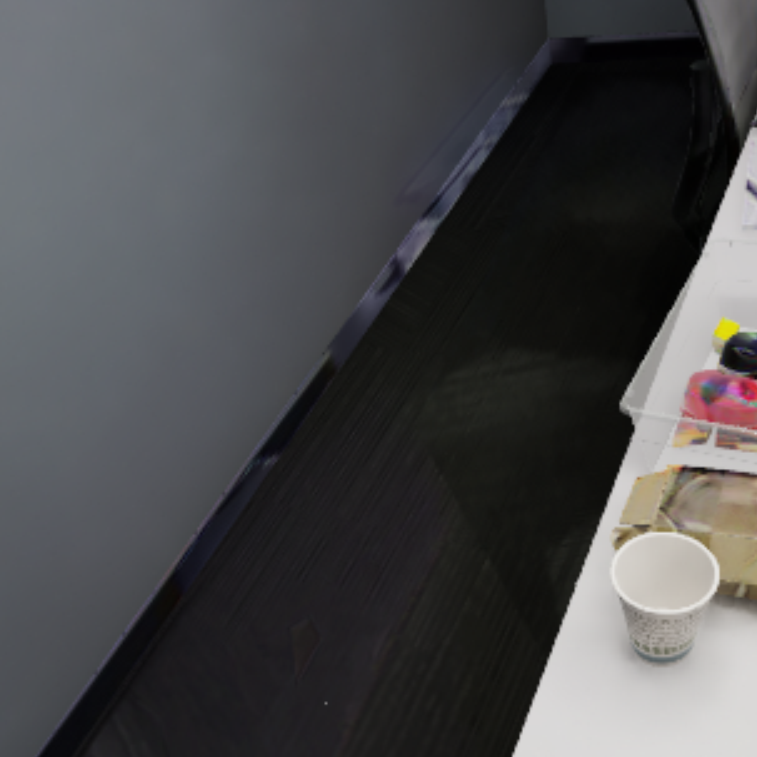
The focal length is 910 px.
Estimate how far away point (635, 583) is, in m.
0.85
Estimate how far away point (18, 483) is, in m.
1.62
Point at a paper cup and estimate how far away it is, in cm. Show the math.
Position in the image: (645, 568)
Endpoints: (652, 532), (689, 652)
Apparent size = sqrt((689 - 652)**2 + (652 - 532)**2) = 126 px
Physical size ~ 11.8 cm
Depth = focal length * physical size / apparent size = 910 * 11.8 / 126 = 85.2 cm
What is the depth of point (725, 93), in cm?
145.0
